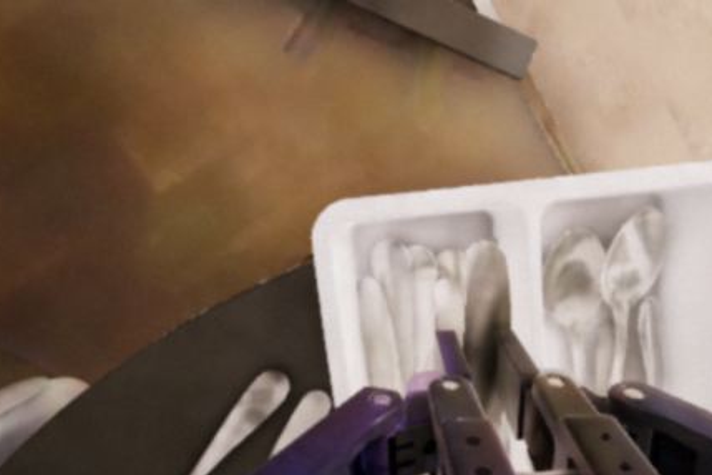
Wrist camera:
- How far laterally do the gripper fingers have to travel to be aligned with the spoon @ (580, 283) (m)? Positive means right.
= +0.075
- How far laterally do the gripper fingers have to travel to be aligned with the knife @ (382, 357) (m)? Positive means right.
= -0.035
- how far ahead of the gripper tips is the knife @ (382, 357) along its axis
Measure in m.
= 0.075
